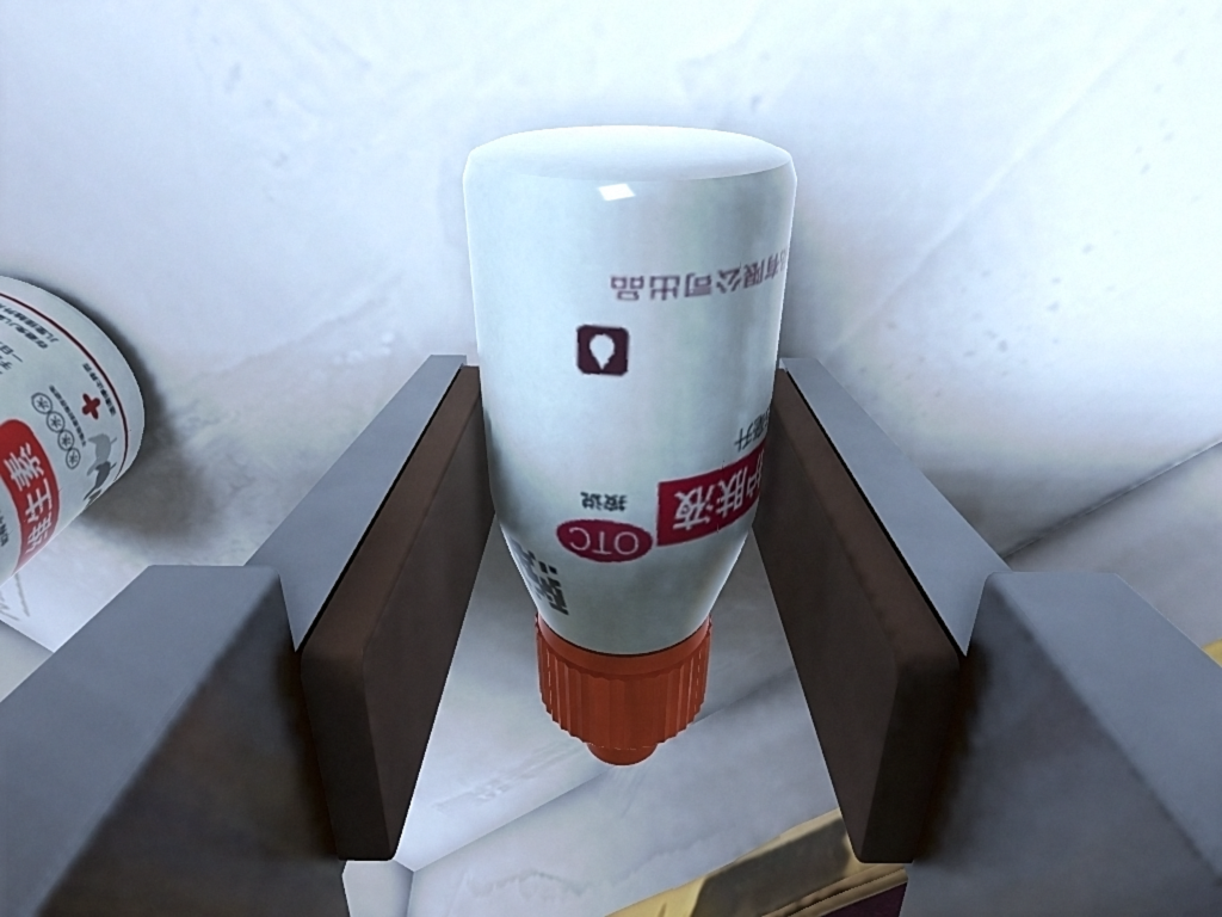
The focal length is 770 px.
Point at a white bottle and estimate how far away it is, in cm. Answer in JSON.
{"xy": [645, 401], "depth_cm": 6.0}
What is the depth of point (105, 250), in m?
0.107
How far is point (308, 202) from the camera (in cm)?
10.3
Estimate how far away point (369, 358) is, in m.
0.114
